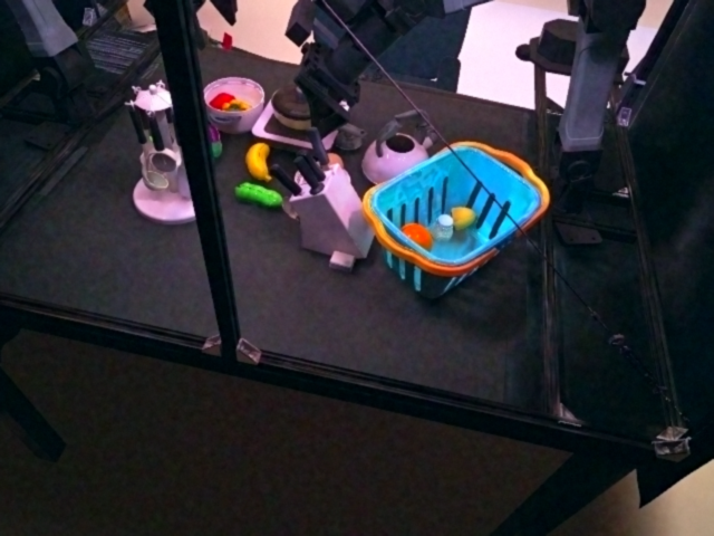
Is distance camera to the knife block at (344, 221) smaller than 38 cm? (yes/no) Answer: No
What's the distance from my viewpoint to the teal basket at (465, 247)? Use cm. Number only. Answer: 92
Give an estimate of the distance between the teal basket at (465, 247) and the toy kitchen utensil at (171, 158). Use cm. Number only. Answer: 49
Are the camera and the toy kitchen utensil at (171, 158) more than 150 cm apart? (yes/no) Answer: No
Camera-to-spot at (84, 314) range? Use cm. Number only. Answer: 76
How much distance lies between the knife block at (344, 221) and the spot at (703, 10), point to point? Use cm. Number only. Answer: 70
